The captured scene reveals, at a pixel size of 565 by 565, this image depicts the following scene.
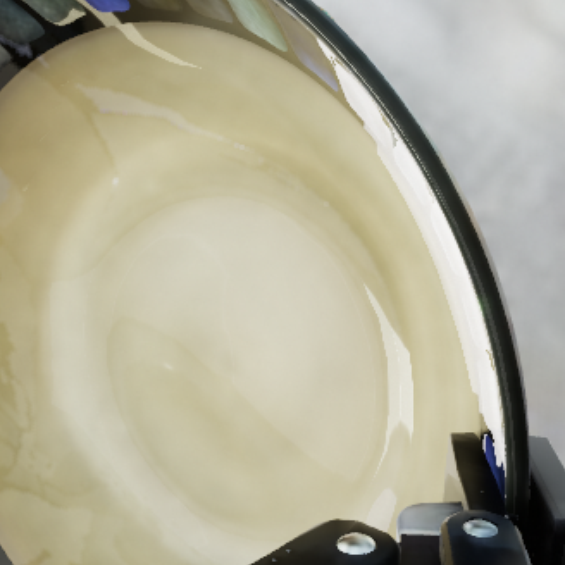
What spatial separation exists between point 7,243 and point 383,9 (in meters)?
0.125

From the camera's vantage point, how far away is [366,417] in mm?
207

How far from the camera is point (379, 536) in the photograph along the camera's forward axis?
0.117 meters

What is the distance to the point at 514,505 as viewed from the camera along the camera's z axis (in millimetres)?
129

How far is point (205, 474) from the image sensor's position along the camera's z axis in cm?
23.9

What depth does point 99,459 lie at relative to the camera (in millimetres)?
257

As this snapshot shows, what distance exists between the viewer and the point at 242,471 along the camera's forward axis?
0.231m

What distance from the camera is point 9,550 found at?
0.250 meters

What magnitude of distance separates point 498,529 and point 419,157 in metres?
0.057

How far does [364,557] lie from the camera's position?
4.43 inches

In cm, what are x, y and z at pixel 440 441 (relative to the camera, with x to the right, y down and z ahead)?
(3.5, 3.5, 18.4)

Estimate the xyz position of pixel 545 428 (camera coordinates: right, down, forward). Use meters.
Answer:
(0.077, 0.043, 0.244)

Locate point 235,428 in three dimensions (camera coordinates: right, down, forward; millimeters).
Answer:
(-12, 39, 230)

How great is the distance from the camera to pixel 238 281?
0.225m
